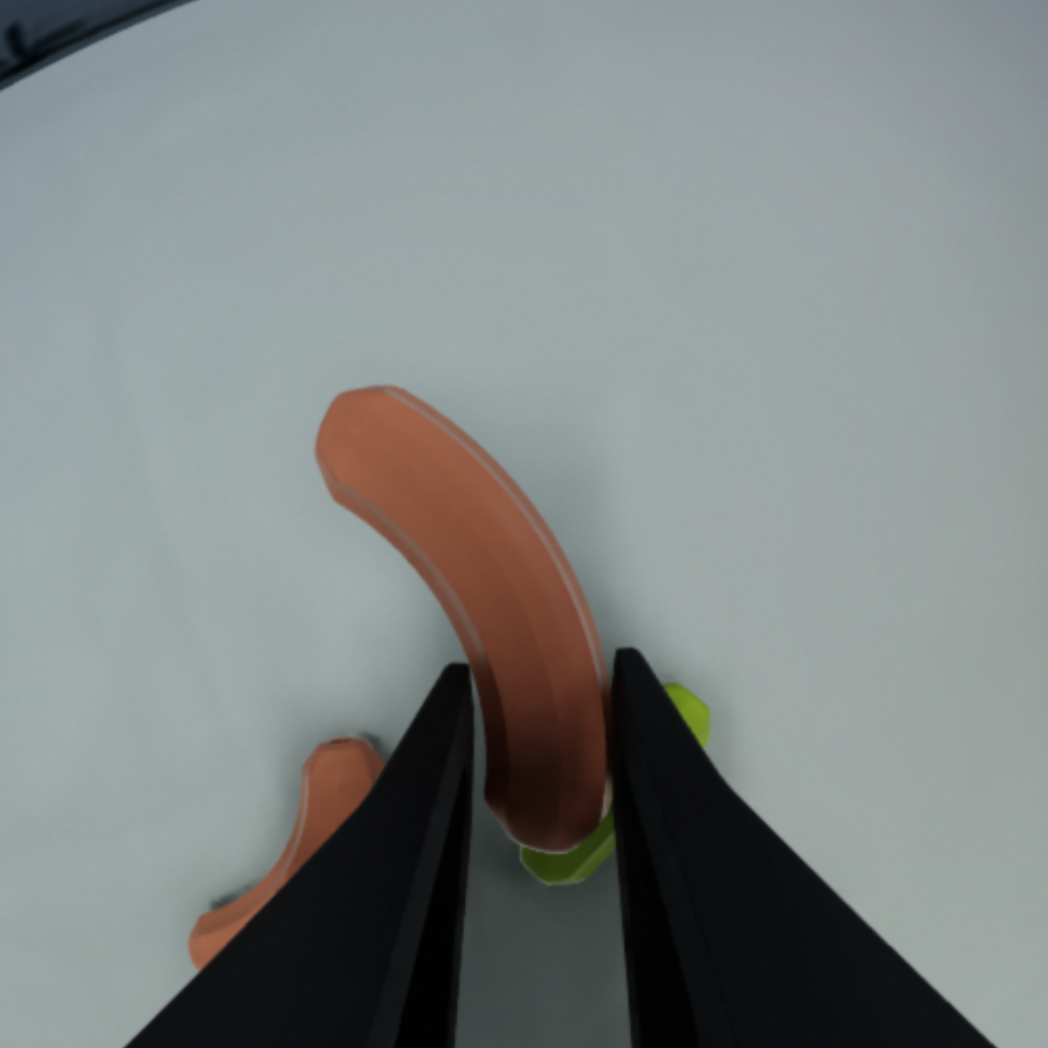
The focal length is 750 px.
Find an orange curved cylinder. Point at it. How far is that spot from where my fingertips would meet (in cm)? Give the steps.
Where the fingertips would meet: pixel (541, 681), depth ≈ 11.0 cm
Orange curved cylinder: pixel (543, 710), depth ≈ 9.9 cm
Forward = object depth - fingertip depth = 9.9 - 11.0 = -1.1 cm
Right of the fingertips ≈ 0.0 cm
Down from the fingertips ≈ 0.2 cm
Distance = √(forward² + right² + down²) = √((-1.1)² + 0.0² + 0.2²) = 1.1 cm
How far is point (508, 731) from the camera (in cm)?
10.0
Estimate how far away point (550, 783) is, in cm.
9.9
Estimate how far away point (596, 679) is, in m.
0.103
